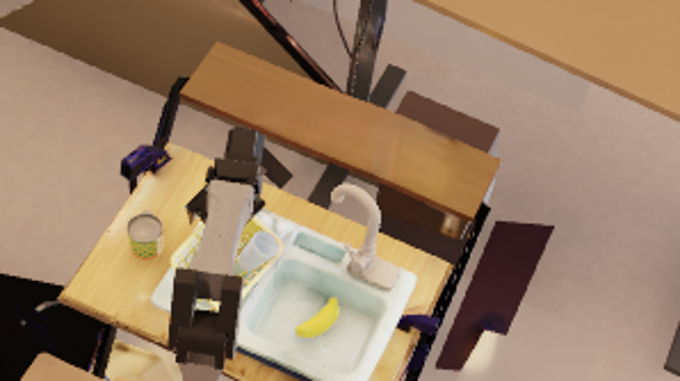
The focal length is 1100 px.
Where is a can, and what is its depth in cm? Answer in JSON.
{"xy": [144, 231], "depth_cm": 194.9}
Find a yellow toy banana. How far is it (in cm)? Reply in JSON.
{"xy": [309, 329], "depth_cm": 187.9}
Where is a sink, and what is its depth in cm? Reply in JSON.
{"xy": [361, 304], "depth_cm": 191.8}
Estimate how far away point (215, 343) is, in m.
1.48
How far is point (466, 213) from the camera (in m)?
1.99
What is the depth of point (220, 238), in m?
1.50
